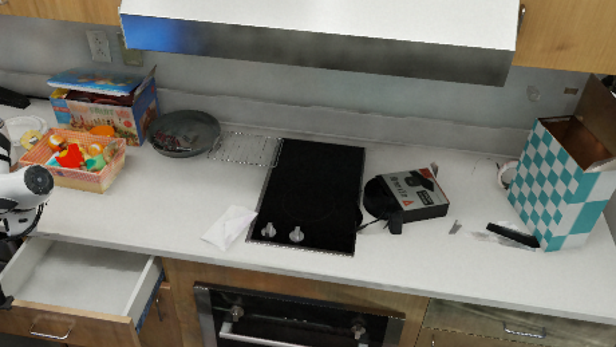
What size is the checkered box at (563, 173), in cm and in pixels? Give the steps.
Actual span ≈ 42.6 cm
Edges: (530, 232), (611, 91)
Span in pixels = √((611 − 530)² + (232 − 91)²) = 163 px
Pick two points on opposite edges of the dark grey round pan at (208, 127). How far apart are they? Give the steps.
Actual span ≈ 24.3 cm
Edges: (146, 133), (219, 133)
Span in pixels = 219 − 146 = 73 px
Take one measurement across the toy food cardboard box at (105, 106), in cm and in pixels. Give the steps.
Actual span ≈ 33.7 cm
Edges: (53, 108), (159, 105)
Span in pixels = √((159 − 53)² + (108 − 105)²) = 106 px
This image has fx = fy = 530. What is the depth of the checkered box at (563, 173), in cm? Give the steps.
Distance from the camera = focal length × actual span ÷ span in pixels = 530 × 42.6 ÷ 163 = 138.5 cm
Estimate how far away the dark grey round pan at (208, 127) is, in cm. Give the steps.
Distance from the camera = focal length × actual span ÷ span in pixels = 530 × 24.3 ÷ 73 = 176.4 cm
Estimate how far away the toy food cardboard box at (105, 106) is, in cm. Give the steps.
Distance from the camera = focal length × actual span ÷ span in pixels = 530 × 33.7 ÷ 106 = 168.5 cm
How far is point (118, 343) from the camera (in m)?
1.372
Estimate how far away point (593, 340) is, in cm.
139.7
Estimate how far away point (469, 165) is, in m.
1.721
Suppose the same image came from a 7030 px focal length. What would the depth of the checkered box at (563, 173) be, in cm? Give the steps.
Distance from the camera = focal length × actual span ÷ span in pixels = 7030 × 42.6 ÷ 163 = 1837.3 cm
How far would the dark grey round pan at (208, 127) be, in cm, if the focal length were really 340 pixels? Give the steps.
Distance from the camera = focal length × actual span ÷ span in pixels = 340 × 24.3 ÷ 73 = 113.2 cm
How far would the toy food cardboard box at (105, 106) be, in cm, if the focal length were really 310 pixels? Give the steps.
Distance from the camera = focal length × actual span ÷ span in pixels = 310 × 33.7 ÷ 106 = 98.6 cm
